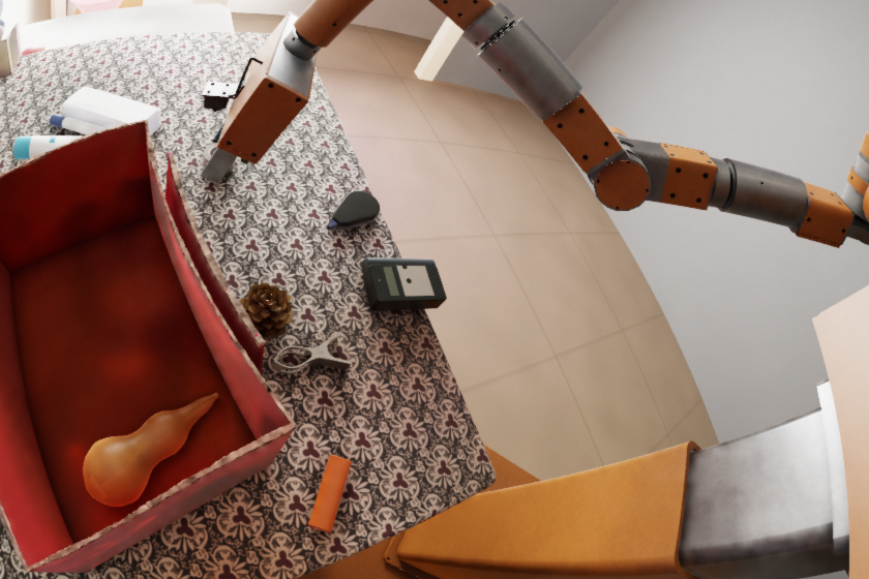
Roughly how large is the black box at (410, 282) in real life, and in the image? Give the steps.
True span ≈ 8.8 cm
Edges: (364, 284), (441, 281)
Span in pixels = √((441 − 364)² + (284 − 281)²) = 77 px
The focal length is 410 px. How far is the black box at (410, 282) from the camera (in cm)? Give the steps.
Depth = focal length × true span ÷ span in pixels = 410 × 8.8 ÷ 77 = 46.9 cm
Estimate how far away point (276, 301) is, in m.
0.336
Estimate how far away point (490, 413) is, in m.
1.372
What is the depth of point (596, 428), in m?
1.587
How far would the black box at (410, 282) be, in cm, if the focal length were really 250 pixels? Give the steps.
Depth = focal length × true span ÷ span in pixels = 250 × 8.8 ÷ 77 = 28.6 cm
